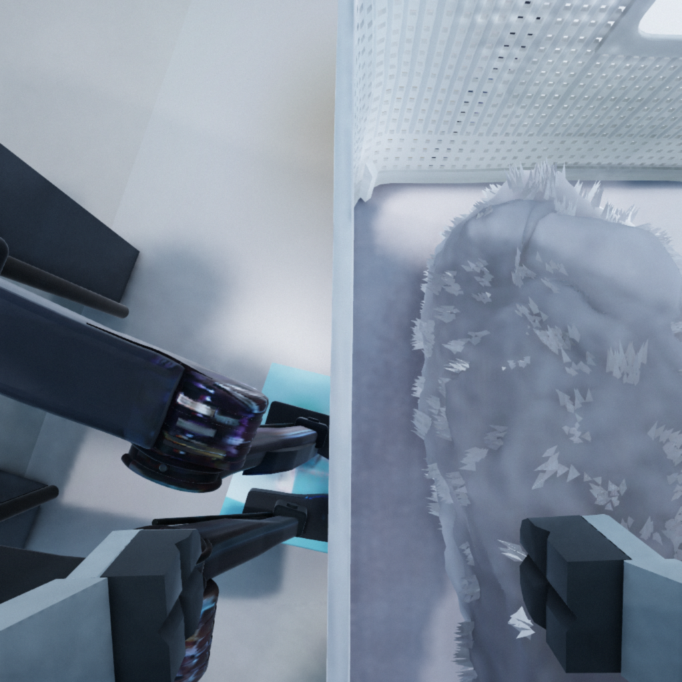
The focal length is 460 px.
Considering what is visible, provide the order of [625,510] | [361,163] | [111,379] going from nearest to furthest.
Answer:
1. [625,510]
2. [361,163]
3. [111,379]

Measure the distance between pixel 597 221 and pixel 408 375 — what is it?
99mm

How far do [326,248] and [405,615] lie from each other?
85.8 cm

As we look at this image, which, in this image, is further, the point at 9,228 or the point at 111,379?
the point at 9,228

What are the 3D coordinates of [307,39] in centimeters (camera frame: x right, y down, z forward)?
(-7.6, -67.8, 103.7)

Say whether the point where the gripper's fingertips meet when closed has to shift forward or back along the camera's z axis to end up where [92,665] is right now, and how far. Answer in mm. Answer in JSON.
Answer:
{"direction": "back", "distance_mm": 22}

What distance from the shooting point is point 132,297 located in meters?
0.96

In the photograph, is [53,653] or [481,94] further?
[481,94]

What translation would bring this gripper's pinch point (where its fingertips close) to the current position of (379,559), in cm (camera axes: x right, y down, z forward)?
(1.3, 5.3, 11.1)

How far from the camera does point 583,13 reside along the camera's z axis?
0.430 ft

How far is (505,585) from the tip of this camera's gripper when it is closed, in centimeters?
3.4

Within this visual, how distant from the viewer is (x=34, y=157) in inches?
38.35

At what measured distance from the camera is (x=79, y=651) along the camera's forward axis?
0.06 m

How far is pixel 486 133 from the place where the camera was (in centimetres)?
18.6

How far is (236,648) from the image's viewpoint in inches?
35.49

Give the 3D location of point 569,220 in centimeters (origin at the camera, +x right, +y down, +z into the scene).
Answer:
(6.7, -3.5, 13.5)

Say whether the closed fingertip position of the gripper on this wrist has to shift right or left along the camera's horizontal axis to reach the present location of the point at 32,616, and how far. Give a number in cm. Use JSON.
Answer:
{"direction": "left", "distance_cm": 4.3}

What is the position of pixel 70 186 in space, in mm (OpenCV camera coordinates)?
(-571, -325, 972)

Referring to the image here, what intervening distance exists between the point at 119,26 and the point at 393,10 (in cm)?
118.4

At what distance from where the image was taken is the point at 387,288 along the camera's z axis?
8.28 inches

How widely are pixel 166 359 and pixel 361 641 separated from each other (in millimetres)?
282

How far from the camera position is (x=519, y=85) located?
0.16 meters

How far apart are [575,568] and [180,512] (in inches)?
38.32

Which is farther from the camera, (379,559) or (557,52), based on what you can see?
(379,559)

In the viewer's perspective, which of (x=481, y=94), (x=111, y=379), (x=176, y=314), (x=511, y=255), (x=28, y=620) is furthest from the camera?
(x=176, y=314)

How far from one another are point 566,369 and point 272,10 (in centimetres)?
120.9

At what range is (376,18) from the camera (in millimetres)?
124
